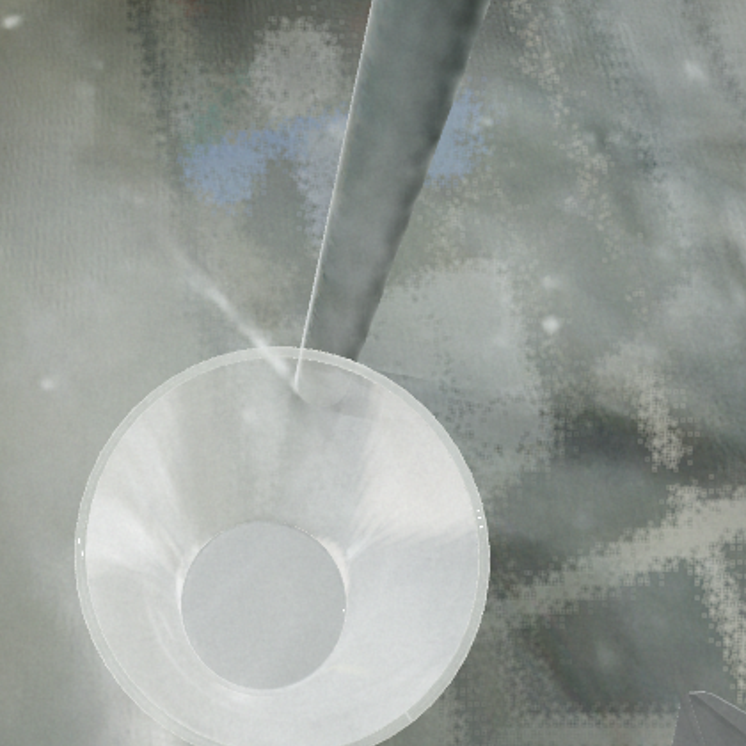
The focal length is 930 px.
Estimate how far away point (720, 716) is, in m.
0.095
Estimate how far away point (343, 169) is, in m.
0.162
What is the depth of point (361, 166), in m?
0.155
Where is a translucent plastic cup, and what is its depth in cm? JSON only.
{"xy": [263, 551], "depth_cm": 24.7}
